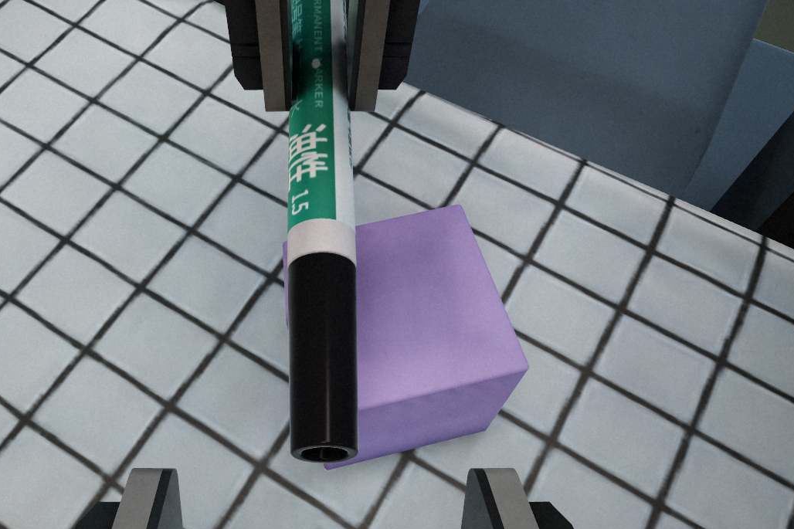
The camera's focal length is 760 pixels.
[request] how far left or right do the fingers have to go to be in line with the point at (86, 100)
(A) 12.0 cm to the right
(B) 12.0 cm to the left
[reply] B
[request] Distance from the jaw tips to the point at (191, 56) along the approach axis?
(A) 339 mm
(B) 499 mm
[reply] A
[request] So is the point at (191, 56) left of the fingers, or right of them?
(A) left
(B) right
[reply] A
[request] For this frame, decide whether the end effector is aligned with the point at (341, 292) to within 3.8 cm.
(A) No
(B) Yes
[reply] B
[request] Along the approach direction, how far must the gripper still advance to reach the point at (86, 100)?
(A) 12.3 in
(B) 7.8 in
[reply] A
